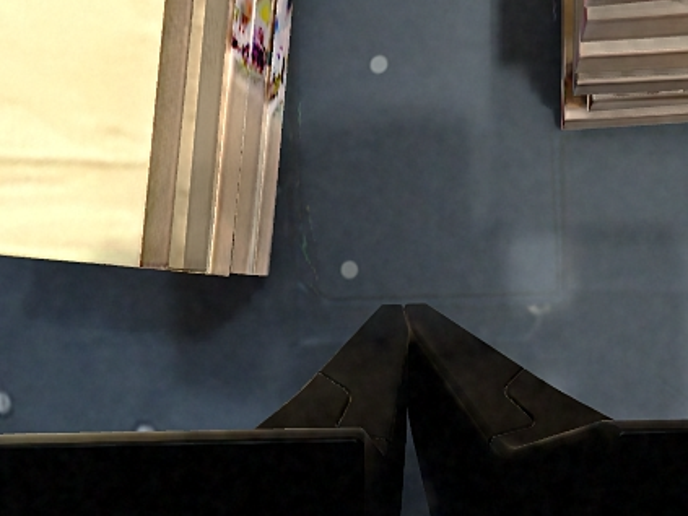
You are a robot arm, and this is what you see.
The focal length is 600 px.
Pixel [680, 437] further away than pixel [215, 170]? No
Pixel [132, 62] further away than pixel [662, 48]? Yes
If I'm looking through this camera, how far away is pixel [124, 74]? 7.1 inches
